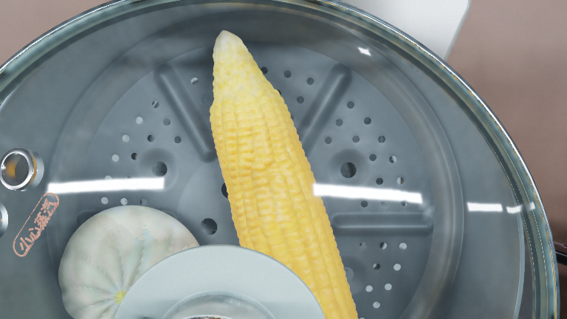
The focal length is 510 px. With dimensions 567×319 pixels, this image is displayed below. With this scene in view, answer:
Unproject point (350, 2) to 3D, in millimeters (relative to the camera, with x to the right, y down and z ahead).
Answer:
(28, -66, 213)

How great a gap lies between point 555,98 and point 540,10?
7.0 cm

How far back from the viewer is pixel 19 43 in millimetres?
416

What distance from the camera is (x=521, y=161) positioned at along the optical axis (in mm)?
176

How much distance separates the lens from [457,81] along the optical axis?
0.176m

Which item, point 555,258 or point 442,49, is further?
point 442,49

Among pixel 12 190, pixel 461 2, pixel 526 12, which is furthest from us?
pixel 526 12

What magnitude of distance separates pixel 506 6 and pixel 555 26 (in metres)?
0.042

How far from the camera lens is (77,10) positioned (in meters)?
0.410

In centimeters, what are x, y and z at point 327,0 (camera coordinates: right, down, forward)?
(1.5, -5.3, 17.0)

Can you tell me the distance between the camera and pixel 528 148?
41.8 cm

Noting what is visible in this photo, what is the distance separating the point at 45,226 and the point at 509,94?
0.366m

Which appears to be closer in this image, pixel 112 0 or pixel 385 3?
pixel 112 0

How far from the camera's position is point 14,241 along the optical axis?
0.537 feet

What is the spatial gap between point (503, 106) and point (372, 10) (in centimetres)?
24.4

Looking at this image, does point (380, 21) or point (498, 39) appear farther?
point (498, 39)

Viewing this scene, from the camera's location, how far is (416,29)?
8.45 inches

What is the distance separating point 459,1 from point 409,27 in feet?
0.076

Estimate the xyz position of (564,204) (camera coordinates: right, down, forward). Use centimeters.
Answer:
(23.3, 3.7, 42.4)

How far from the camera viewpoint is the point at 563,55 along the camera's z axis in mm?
405

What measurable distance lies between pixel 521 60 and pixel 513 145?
10.50 inches

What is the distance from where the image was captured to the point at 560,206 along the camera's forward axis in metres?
0.425

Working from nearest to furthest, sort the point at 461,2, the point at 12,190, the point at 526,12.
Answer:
the point at 12,190, the point at 461,2, the point at 526,12
